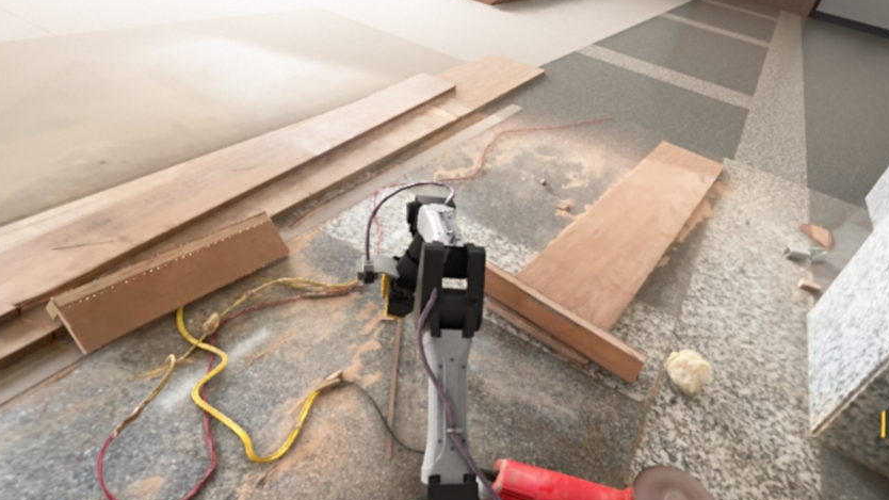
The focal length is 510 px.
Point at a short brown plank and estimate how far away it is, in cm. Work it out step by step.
Pixel: (110, 302)
Endpoints: (156, 256), (181, 306)
Span in pixels = √((181 − 156)² + (306 − 256)²) = 56 px
Physical span ≈ 10.7 cm
Distance = focal length × physical span ÷ span in pixels = 510 × 10.7 ÷ 56 = 97.4 cm
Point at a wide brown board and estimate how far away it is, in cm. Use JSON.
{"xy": [647, 219], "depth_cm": 161.6}
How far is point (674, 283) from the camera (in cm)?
139.5
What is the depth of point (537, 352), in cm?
108.7
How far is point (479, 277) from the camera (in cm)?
72.9
